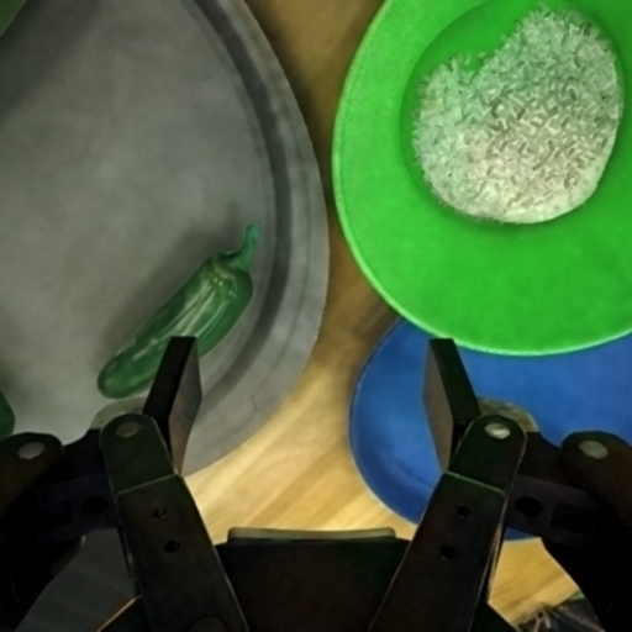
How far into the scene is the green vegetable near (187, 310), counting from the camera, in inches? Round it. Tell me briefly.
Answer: Roughly 10 in from the viewpoint.
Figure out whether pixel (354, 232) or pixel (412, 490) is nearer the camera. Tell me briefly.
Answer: Pixel (354, 232).
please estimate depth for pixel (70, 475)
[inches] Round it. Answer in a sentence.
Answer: It's about 5 in away.
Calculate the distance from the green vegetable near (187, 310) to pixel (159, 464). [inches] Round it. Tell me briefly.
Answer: Approximately 6 in.
